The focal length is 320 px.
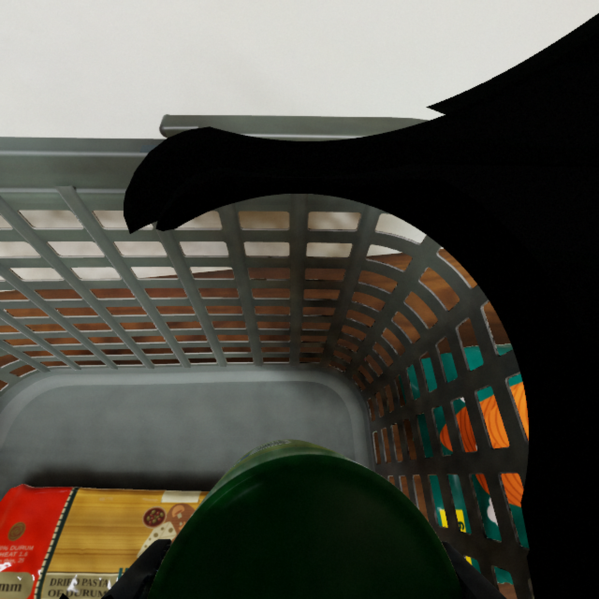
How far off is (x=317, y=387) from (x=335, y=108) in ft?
0.847

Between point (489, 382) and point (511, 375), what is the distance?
0.045 ft

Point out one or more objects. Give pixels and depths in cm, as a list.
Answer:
- grey plastic basket (179,421): 31.3 cm

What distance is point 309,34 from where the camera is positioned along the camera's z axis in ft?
0.717

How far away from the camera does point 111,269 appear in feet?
1.311

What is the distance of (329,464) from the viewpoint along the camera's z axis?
0.240 feet

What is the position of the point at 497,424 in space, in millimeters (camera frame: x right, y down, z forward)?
(173, 109, 280)

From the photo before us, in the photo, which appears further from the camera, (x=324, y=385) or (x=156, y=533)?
(x=324, y=385)

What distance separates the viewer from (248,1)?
0.200 m

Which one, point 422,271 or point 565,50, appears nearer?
point 565,50

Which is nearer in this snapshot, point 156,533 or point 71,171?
point 71,171

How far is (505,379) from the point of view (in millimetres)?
136

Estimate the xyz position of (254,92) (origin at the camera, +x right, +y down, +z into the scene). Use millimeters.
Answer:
(-35, -159, 245)

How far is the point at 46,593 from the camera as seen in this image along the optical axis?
229 millimetres

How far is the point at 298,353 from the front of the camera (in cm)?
30.2

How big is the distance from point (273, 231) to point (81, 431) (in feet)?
0.937

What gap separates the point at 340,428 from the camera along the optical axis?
0.313 meters

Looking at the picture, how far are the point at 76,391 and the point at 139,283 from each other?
0.640ft
